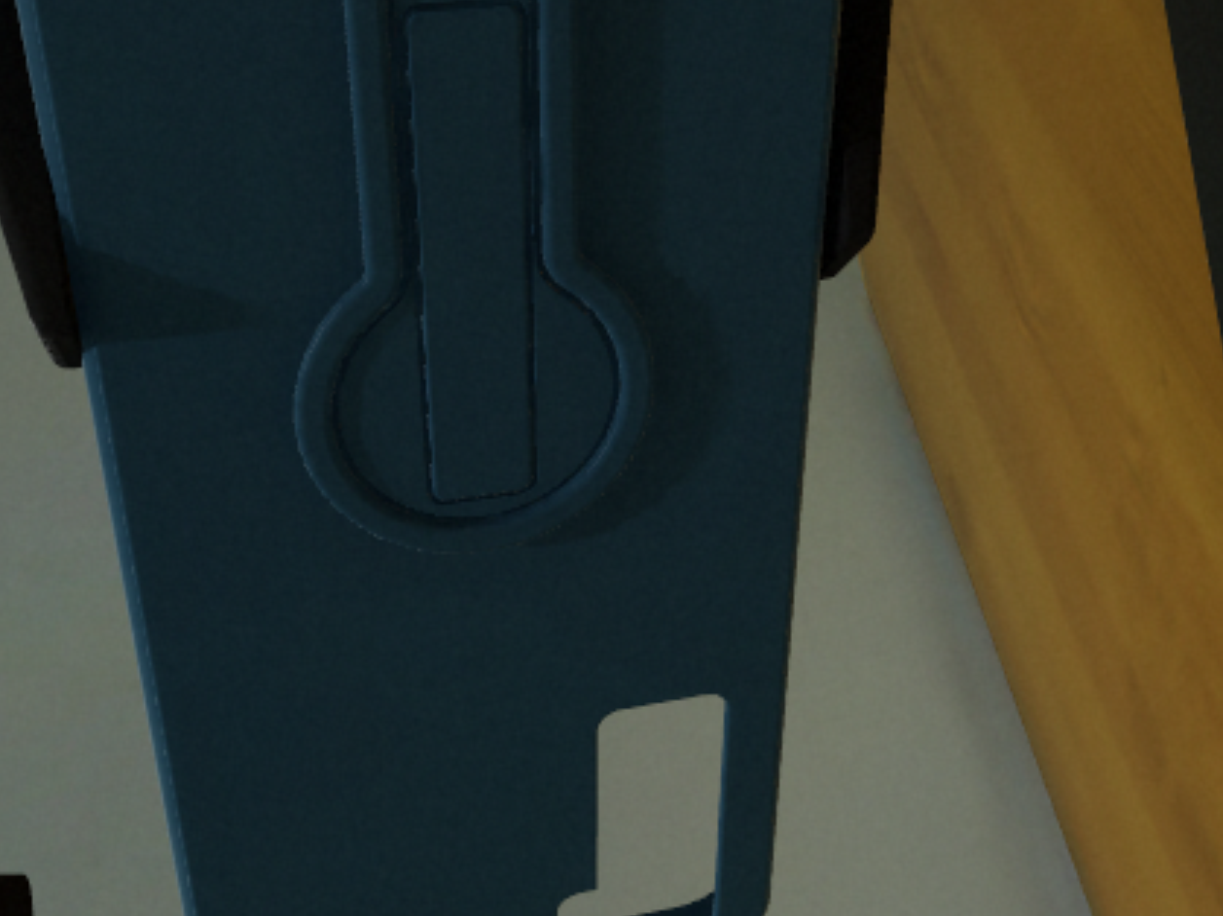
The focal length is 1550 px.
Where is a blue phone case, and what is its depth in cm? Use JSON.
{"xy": [313, 161], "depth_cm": 14.9}
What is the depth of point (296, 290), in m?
0.15
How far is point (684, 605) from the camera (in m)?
0.19
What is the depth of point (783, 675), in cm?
19.8
